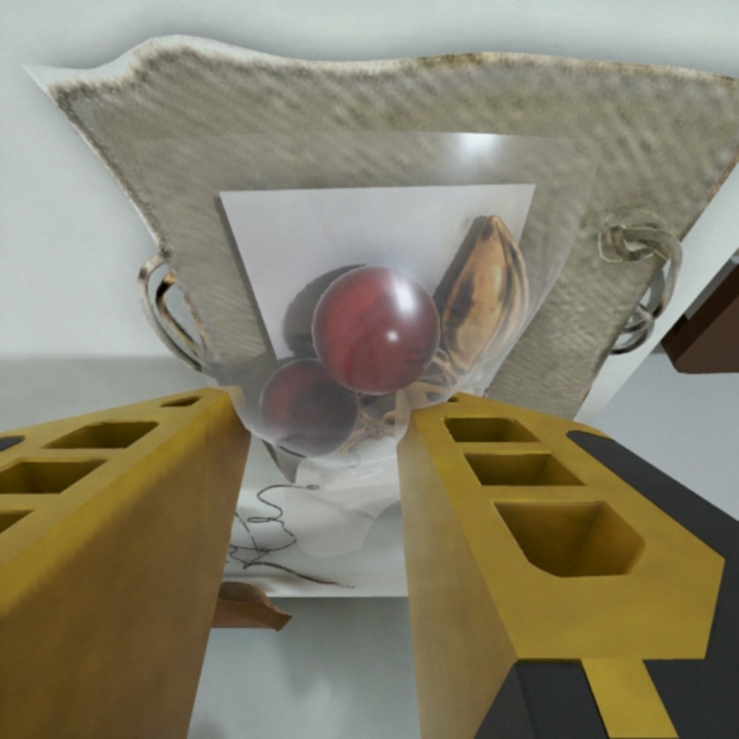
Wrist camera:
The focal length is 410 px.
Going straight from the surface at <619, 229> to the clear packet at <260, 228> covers 59 mm.
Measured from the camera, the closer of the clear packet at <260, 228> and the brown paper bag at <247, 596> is the clear packet.
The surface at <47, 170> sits 66 mm from the camera.
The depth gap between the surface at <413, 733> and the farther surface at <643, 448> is 186 mm.
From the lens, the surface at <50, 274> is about 83 mm away.
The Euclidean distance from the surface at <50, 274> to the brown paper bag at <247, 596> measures 473 mm.
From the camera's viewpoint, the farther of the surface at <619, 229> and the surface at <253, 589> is the surface at <253, 589>.
